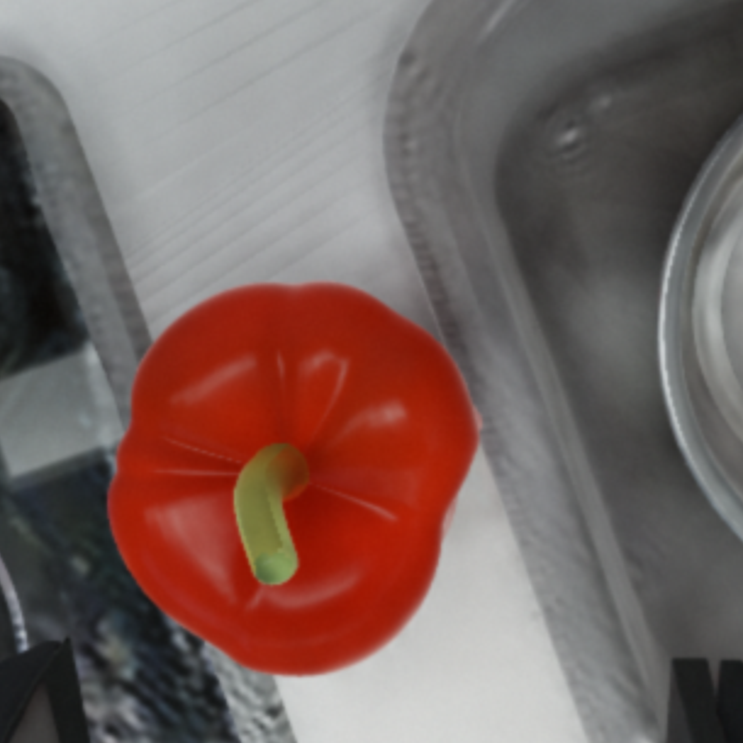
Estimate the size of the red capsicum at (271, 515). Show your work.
True span: about 4.9 cm
Endpoints: (225, 655), (348, 285)
Apparent span = sqrt((348 - 225)^2 + (655 - 285)^2) = 390 px
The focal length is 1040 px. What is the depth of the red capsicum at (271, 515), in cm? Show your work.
Depth = focal length * true span / apparent span = 1040 * 4.9 / 390 = 13.1 cm
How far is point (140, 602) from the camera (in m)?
0.183
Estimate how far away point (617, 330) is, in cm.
23.8
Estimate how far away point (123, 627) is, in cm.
18.4
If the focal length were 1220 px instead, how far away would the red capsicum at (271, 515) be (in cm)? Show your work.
Depth = focal length * true span / apparent span = 1220 * 4.9 / 390 = 15.3 cm
